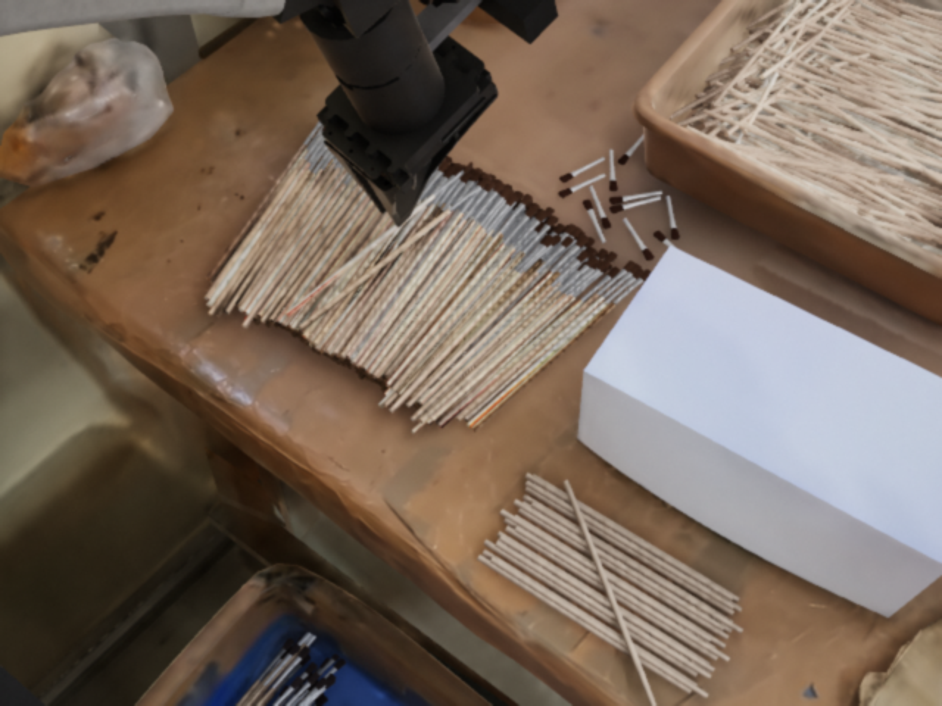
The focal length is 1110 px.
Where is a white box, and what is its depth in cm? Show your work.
Location: (835, 466)
Edges: (729, 539), (836, 326)
Size in the image = √((836 − 729)² + (539 − 326)²) = 238 px
Real size ≈ 14.6 cm
Depth = focal length × real size ÷ size in the image = 1110 × 14.6 ÷ 238 = 68.1 cm
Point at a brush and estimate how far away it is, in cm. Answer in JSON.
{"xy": [337, 297], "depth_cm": 75.2}
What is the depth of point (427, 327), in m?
0.750
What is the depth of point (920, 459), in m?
0.626
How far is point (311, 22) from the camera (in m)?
0.591
